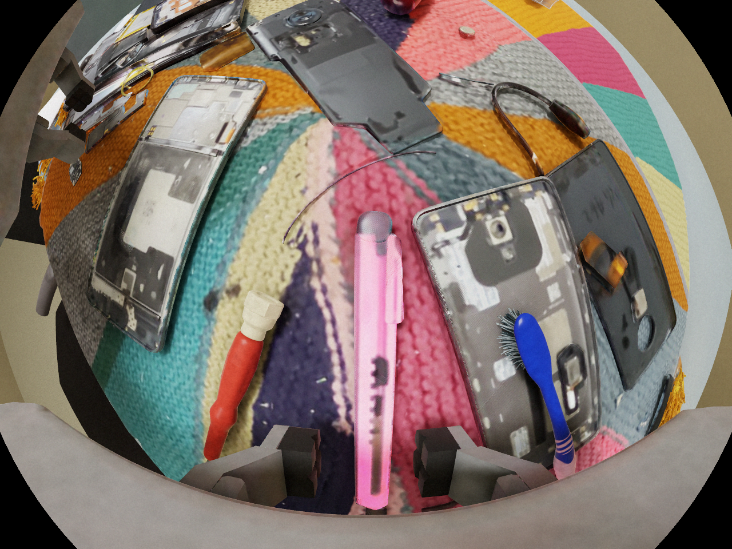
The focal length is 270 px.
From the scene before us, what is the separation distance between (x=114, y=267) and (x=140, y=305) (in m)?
0.03

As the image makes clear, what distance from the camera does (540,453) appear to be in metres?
0.11

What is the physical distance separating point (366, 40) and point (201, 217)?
13.4 cm

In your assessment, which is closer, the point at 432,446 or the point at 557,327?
the point at 432,446

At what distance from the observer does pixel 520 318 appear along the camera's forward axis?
0.09 m

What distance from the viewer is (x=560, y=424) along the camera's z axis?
0.09 metres

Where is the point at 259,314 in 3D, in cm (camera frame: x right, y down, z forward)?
(-4.0, 1.5, 9.8)

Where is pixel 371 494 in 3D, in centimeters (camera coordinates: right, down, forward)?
(0.3, 10.3, 10.0)

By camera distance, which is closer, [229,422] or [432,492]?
[432,492]

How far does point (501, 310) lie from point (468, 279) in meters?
0.02

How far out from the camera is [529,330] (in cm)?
9.3

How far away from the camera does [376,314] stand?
0.344ft

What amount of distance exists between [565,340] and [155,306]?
203 mm

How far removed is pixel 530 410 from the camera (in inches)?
4.20

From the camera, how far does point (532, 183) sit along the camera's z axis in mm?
111

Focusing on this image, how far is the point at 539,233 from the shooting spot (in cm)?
11.0
